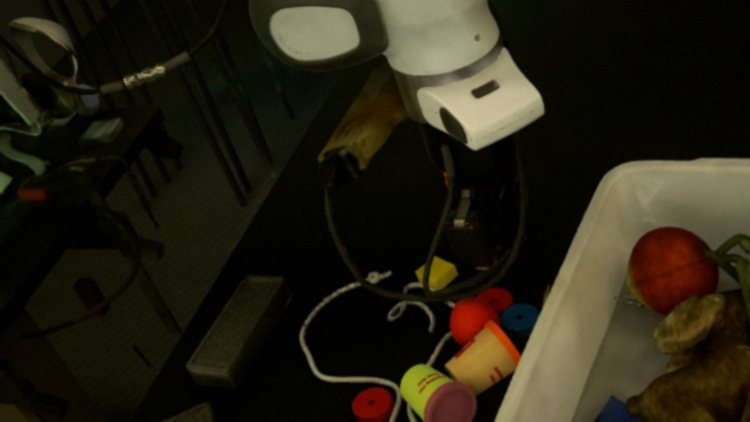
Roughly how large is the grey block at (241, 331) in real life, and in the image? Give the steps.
Physical size ~ 13.1 cm
Opposite edges: (205, 386), (278, 276)
Size in pixels = sqrt((278 - 205)**2 + (386 - 276)**2) = 132 px
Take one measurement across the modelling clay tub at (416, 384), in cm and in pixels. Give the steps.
Physical size ~ 3.5 cm
Opposite edges: (409, 403), (434, 369)
Size in pixels = sqrt((434 - 409)**2 + (403 - 369)**2) = 42 px
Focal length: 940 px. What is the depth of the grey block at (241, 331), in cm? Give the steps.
Depth = focal length * physical size / size in pixels = 940 * 13.1 / 132 = 93.3 cm
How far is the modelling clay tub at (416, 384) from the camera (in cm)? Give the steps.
Depth = focal length * physical size / size in pixels = 940 * 3.5 / 42 = 78.3 cm
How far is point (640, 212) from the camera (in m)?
0.864
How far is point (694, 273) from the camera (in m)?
0.766
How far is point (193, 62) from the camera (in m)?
2.290
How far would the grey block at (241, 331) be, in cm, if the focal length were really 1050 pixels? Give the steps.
Depth = focal length * physical size / size in pixels = 1050 * 13.1 / 132 = 104.2 cm
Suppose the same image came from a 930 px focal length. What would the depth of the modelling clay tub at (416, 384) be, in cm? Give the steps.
Depth = focal length * physical size / size in pixels = 930 * 3.5 / 42 = 77.5 cm
